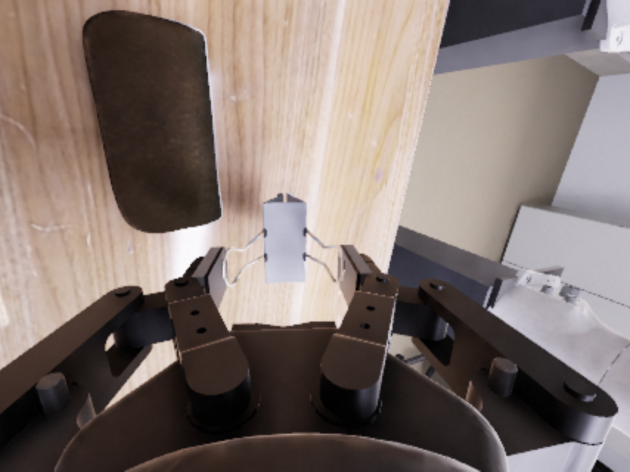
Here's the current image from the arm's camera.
> Check which of the surface at (505, 272) and the grey paper clamp seen at (278, 224) is farther from the camera.
surface at (505, 272)
> Check which of the rounded rectangular slab seen at (158, 56) and the surface at (562, 409) is farther from the camera.
rounded rectangular slab seen at (158, 56)
> Check which of the surface at (84, 168) and the surface at (223, 98) is farther from the camera.
surface at (223, 98)
> Check which of the surface at (140, 370) and the surface at (71, 280) is farther from the camera.
surface at (140, 370)
> Give the depth of the surface at (163, 139) relative to the camera. Use metres.
0.162
> dist the surface at (223, 98) to the rounded rectangular slab seen at (158, 56), in metres?
0.052
> distance from the grey paper clamp seen at (278, 224) to the surface at (505, 272), in metres?
0.532
